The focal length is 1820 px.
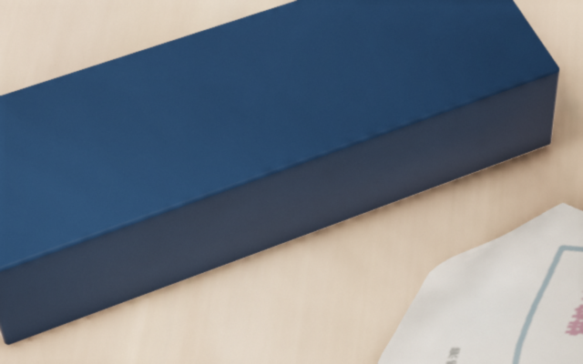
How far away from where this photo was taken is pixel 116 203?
45.2cm

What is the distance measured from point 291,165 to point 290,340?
4.6 cm

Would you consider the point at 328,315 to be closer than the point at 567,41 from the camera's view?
Yes

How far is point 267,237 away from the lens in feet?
1.574

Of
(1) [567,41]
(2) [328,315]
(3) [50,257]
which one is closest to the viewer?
(3) [50,257]

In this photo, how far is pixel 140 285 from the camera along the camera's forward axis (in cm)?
47.0

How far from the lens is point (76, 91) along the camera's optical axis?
472 mm

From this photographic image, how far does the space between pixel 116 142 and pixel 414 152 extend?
8.0 centimetres

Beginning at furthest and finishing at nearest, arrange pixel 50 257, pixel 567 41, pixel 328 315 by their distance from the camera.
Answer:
pixel 567 41 → pixel 328 315 → pixel 50 257

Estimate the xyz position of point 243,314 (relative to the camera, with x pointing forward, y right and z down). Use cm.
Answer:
(47.3, -1.2, 3.4)

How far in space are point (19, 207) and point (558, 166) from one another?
0.501 feet

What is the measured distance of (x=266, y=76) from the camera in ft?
1.567

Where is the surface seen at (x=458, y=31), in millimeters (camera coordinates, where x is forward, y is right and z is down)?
(489, 45, -41)

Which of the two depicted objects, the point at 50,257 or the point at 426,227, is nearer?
the point at 50,257

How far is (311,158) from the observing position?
463 millimetres

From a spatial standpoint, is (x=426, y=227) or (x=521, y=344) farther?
(x=426, y=227)

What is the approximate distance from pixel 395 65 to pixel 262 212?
0.175 feet

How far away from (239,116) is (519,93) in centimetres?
7.6

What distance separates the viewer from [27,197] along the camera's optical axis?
0.452 m

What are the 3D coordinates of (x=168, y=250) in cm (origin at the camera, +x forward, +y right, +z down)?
(46.4, -3.1, 1.8)

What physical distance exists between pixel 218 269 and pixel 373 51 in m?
0.071

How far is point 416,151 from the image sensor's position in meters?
0.481

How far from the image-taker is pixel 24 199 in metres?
0.451
